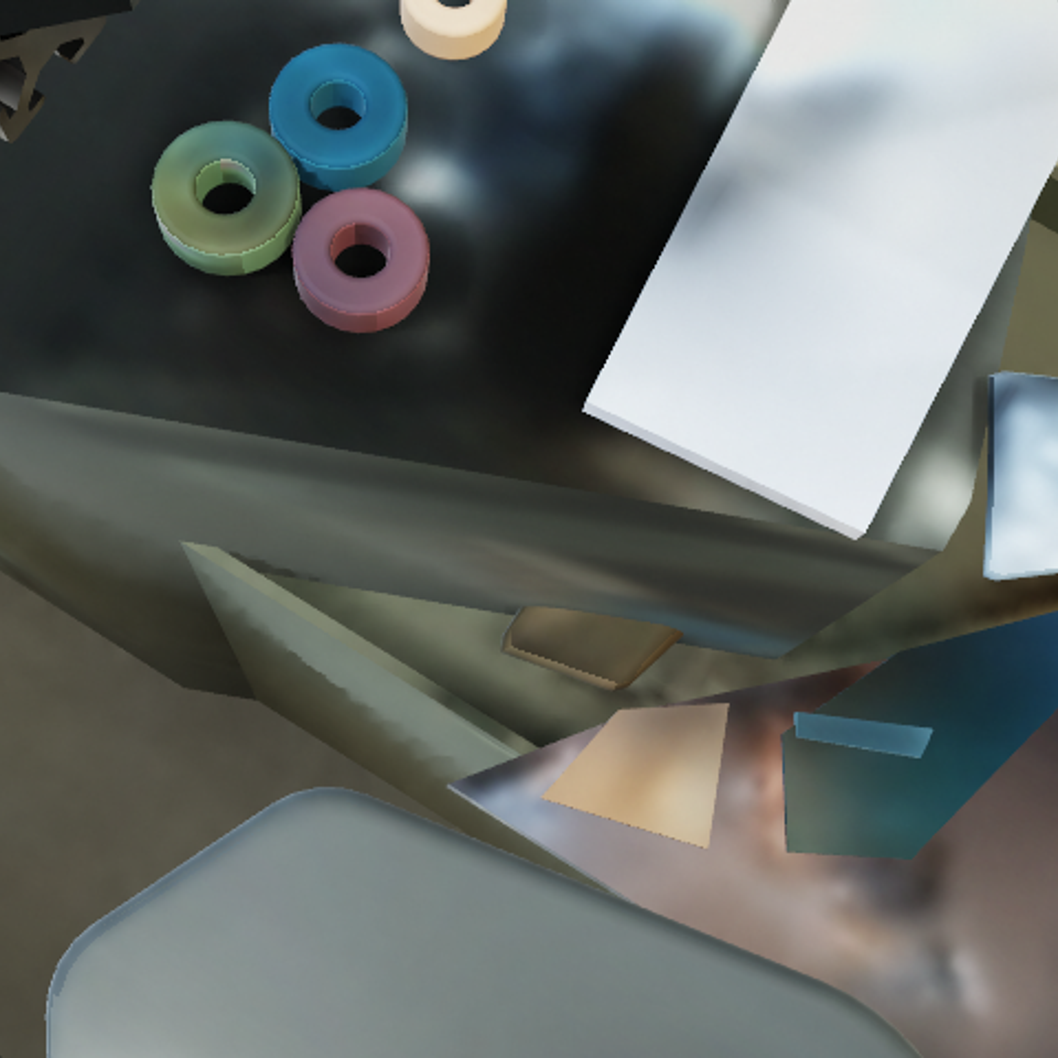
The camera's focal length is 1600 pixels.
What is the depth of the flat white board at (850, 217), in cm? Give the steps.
Actual size ≈ 7.9 cm
Edges: (716, 149), (989, 289)
Apparent size = √((989 - 716)² + (289 - 149)²) = 307 px
Distance from the camera = focal length × actual size / apparent size = 1600 × 7.9 / 307 = 41.2 cm
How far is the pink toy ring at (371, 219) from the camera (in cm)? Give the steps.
Actual size ≈ 3.7 cm
Edges: (361, 187), (361, 332)
Apparent size = 332 - 187 = 145 px
Distance from the camera = focal length × actual size / apparent size = 1600 × 3.7 / 145 = 40.8 cm
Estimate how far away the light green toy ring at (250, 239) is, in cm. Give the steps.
Actual size ≈ 3.9 cm
Edges: (227, 121), (227, 275)
Apparent size = 275 - 121 = 154 px
Distance from the camera = focal length × actual size / apparent size = 1600 × 3.9 / 154 = 40.5 cm
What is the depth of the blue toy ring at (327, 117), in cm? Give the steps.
Actual size ≈ 3.5 cm
Edges: (269, 117), (407, 117)
Apparent size = 407 - 269 = 138 px
Distance from the camera = focal length × actual size / apparent size = 1600 × 3.5 / 138 = 40.6 cm
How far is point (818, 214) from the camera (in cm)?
41.9
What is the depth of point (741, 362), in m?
0.409
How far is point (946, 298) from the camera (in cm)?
41.5
